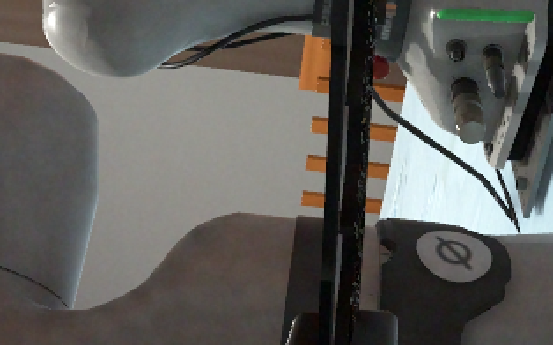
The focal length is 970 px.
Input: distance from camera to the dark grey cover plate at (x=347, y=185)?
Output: The camera is 13.7cm from the dark grey cover plate at (x=347, y=185).
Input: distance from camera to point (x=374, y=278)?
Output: The camera is 42.4cm from point (x=374, y=278).
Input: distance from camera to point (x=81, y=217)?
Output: The camera is 47.8cm from point (x=81, y=217).
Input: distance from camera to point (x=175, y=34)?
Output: The camera is 74.3cm from point (x=175, y=34).
